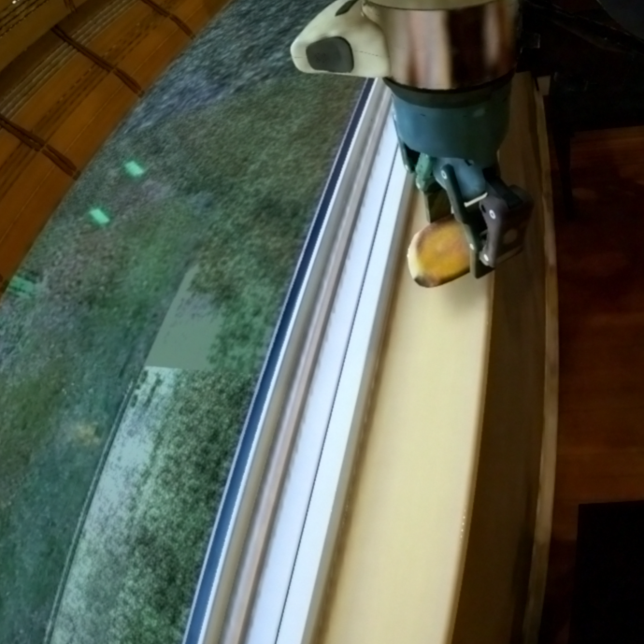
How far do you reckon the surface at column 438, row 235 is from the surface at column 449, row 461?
approx. 181 mm

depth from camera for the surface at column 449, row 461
approx. 332 mm

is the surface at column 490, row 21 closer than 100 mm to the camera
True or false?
false

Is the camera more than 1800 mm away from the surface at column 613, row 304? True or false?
false

